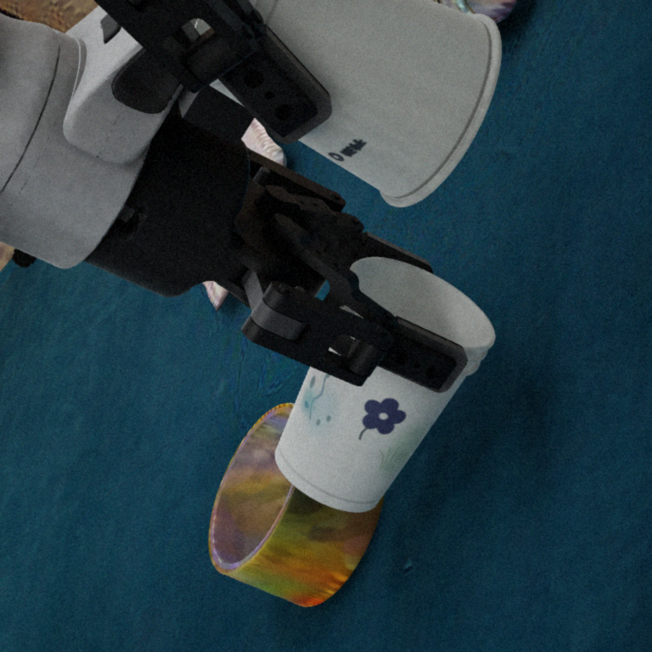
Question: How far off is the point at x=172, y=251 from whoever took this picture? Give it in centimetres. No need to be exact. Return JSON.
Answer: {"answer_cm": 92}

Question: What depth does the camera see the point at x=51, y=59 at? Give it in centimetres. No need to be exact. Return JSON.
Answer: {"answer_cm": 89}

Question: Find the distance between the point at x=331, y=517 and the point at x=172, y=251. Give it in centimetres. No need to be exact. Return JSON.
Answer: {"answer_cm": 21}

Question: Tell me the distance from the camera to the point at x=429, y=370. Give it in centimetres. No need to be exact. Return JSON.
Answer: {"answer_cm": 96}

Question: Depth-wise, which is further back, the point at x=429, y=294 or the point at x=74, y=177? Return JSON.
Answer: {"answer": "point at x=429, y=294"}

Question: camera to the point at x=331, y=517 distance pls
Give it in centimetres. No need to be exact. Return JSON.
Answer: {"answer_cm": 108}

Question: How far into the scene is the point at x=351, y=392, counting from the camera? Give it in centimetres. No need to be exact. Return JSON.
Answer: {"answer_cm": 98}

